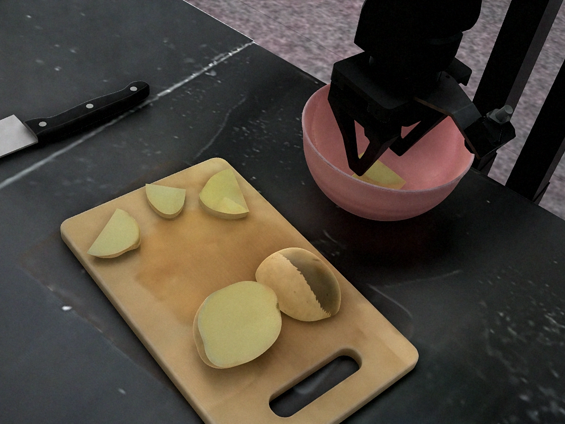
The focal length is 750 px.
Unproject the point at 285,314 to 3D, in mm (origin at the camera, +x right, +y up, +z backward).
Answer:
(2, -77, -568)

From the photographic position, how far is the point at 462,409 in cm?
54.3

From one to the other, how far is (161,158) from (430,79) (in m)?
0.253

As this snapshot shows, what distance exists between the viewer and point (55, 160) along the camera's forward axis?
2.179ft

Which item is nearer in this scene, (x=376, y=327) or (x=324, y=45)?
(x=376, y=327)

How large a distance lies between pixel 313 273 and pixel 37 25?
0.443 meters

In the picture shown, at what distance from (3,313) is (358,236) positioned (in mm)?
290

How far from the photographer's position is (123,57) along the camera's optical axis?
78.1cm

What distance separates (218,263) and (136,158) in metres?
0.148

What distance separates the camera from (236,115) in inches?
29.14

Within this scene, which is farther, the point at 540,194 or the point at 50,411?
the point at 540,194

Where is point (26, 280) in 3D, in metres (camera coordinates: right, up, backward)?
(-0.193, -0.051, -0.572)

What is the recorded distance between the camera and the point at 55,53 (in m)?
0.770

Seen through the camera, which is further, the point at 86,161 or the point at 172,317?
the point at 86,161

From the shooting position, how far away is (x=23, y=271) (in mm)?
577

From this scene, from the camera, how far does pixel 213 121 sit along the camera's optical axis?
72.9 cm

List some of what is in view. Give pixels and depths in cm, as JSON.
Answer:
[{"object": "thick potato end slice", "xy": [124, 227], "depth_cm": 59.2}, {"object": "large potato slice", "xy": [211, 200], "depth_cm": 63.3}]

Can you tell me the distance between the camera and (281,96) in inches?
30.39
